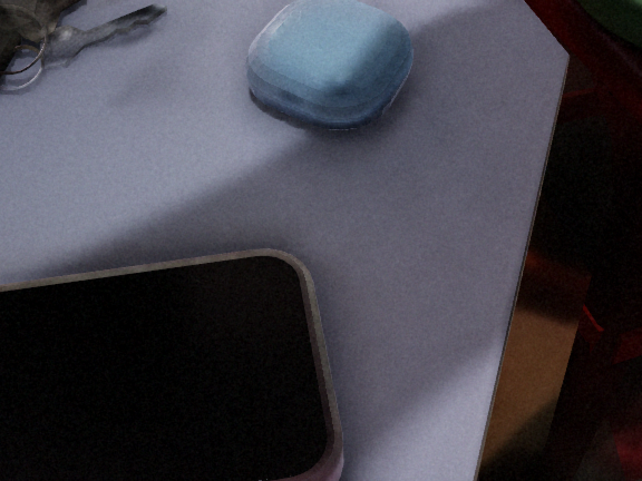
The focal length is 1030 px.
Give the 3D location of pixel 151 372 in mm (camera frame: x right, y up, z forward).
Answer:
(-44, -35, 271)

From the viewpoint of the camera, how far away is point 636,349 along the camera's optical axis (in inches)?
36.05

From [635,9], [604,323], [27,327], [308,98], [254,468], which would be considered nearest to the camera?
[254,468]

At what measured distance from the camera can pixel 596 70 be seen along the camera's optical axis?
2.704 feet

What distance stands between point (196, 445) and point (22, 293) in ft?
0.235

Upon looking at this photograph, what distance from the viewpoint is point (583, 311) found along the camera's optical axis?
91.8 centimetres

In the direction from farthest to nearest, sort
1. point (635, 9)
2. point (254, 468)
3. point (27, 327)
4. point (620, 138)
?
point (620, 138)
point (635, 9)
point (27, 327)
point (254, 468)

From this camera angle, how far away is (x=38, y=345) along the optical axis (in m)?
0.278

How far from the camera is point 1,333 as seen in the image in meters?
0.281

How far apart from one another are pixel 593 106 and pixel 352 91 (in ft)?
2.803

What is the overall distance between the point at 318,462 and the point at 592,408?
772mm

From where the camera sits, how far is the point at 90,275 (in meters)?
0.293

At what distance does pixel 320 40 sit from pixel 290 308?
11.1cm

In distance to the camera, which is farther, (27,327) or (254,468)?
(27,327)

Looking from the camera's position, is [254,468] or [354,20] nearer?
[254,468]

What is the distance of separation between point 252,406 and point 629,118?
0.615 metres

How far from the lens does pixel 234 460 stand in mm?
253

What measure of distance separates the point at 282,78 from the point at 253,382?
0.117 metres

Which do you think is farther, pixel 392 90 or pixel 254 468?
pixel 392 90

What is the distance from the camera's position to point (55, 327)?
0.281 metres

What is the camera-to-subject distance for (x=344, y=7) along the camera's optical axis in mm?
363

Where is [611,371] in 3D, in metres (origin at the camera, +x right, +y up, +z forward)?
(0.267, -0.121, 0.938)

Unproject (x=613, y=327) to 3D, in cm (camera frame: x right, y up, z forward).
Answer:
(25.7, -7.7, 89.6)
